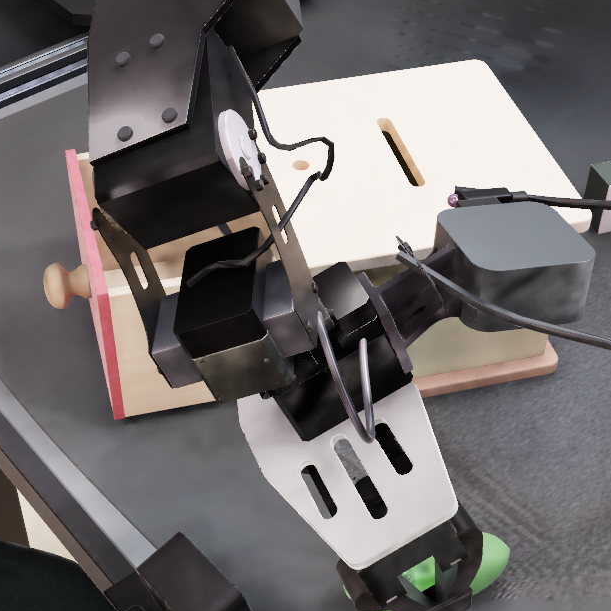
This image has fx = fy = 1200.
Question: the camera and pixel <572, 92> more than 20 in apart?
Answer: Yes

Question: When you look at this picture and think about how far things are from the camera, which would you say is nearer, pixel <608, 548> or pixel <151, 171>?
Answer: Pixel <151, 171>.

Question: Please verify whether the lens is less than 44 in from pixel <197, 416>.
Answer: Yes

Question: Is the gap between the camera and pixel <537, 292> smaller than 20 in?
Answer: Yes

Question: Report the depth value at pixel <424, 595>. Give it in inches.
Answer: That's 19.4 in.

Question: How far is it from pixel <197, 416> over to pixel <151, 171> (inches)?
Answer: I'd say 10.9 in.

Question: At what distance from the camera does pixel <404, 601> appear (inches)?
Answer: Approximately 18.1 in.

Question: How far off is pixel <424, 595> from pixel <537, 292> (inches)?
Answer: I get 5.6 in.

